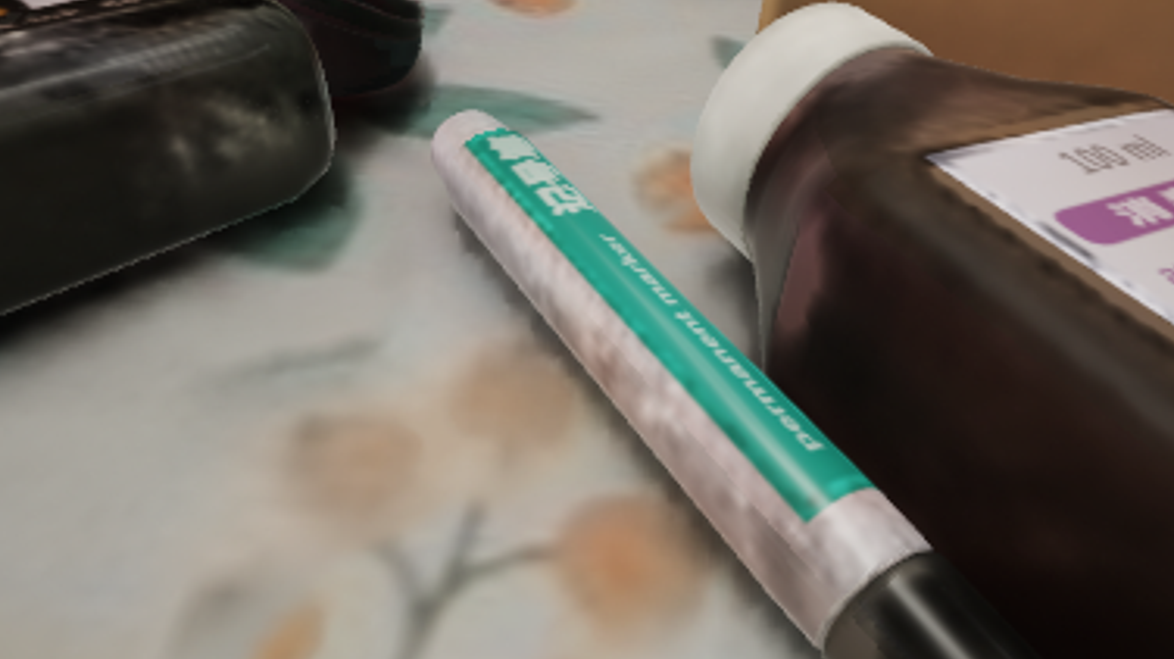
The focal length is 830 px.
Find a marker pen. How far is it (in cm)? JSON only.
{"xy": [535, 220], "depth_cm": 11.5}
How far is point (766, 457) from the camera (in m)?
0.087
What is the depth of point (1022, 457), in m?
0.073
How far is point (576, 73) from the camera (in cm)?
18.6
